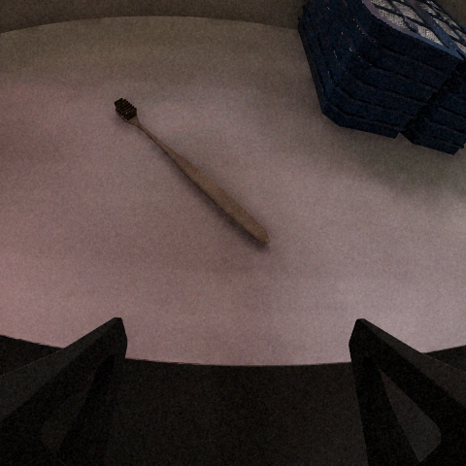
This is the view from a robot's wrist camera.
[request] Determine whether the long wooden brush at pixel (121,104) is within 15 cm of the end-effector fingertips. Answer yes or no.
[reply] No.
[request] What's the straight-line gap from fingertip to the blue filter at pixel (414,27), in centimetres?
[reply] approx 25.5 cm
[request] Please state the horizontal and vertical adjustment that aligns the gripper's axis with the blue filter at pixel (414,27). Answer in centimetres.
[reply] The gripper should go 14.0 cm right and 15.4 cm up.
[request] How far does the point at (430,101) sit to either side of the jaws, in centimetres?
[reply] It comes to 18.1 cm right.
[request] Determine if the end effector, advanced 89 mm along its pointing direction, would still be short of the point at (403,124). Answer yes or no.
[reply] Yes.
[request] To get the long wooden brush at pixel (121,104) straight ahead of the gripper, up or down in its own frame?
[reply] The gripper should go up.
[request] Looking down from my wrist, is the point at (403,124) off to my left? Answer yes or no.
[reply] No.
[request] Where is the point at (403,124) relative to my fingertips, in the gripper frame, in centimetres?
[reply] The hand-frame displacement from the fingertips to the point at (403,124) is 16.0 cm right, 6.8 cm up and 19.0 cm forward.
